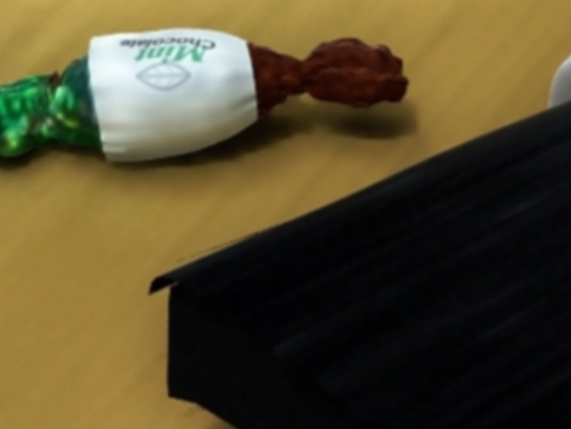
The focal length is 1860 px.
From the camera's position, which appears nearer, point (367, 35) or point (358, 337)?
point (358, 337)

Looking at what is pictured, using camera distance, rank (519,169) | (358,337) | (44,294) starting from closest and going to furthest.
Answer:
(358,337) < (519,169) < (44,294)

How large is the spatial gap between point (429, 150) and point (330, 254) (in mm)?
62

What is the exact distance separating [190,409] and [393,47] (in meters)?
0.082

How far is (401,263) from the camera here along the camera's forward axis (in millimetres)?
188

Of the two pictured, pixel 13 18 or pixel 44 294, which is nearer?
pixel 44 294

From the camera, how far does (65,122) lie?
24.3cm

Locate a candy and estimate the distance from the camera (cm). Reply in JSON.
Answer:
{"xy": [219, 73], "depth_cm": 24.0}

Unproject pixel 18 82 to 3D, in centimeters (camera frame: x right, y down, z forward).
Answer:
(-3.6, -1.8, 25.1)

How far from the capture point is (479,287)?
18.5 centimetres

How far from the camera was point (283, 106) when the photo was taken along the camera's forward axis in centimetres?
25.5

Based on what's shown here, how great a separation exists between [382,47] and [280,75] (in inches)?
0.58

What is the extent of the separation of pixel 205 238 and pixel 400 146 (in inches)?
1.24

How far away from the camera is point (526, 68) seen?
262 mm

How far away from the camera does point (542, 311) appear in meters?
0.182

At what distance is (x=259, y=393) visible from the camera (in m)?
0.186

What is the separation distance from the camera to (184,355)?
19.4 centimetres

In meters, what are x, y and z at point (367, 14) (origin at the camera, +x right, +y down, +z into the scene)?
(0.012, -0.029, 0.273)
